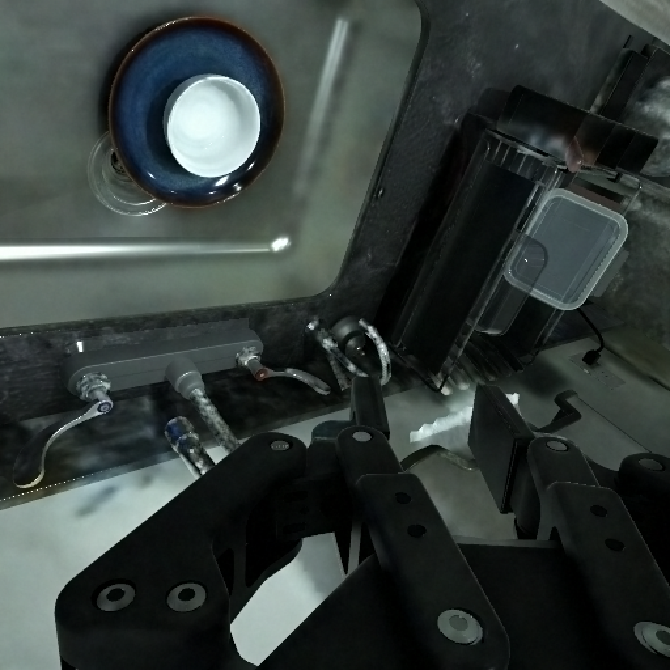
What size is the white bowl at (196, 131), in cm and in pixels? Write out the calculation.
Real size ≈ 11.8 cm
Opposite edges: (211, 74), (211, 176)
Apparent size = 176 − 74 = 102 px
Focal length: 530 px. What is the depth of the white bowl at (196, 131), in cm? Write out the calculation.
Depth = focal length × real size ÷ apparent size = 530 × 11.8 ÷ 102 = 61.3 cm
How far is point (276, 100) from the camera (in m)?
0.684
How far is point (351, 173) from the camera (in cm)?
75.0
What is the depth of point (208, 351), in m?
0.670
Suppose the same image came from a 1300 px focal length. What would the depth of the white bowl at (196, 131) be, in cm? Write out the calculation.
Depth = focal length × real size ÷ apparent size = 1300 × 11.8 ÷ 102 = 150.4 cm
